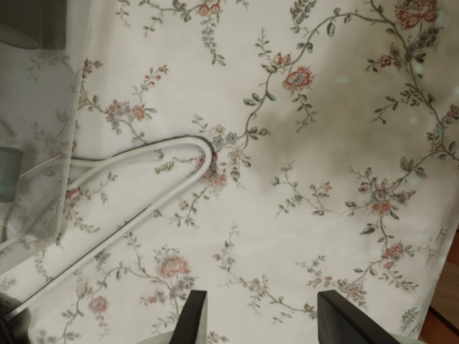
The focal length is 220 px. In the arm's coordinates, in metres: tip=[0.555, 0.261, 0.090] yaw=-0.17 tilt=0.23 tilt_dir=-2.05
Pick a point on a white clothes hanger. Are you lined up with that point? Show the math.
White clothes hanger: at (131, 152)
Where the gripper would land: (251, 214)
Error right in the image ~ -0.129 m
Error up in the image ~ 0.063 m
Image right, in the arm's axes = (cos(yaw), sin(yaw)) = (cos(-0.17), sin(-0.17)) = (0.986, -0.169)
Image up, in the arm's axes = (-sin(yaw), cos(yaw)) = (0.169, 0.986)
Move = error right * image right + error up * image up = -0.129 * (0.986, -0.169) + 0.063 * (0.169, 0.986) = (-0.117, 0.084) m
Target = tip + move = (0.555, 0.261) + (-0.117, 0.084) = (0.438, 0.345) m
Distance to move = sqrt((-0.117)**2 + 0.084**2) = 0.144 m
Lined up (within 0.02 m)? 0.144 >= 0.02, so no
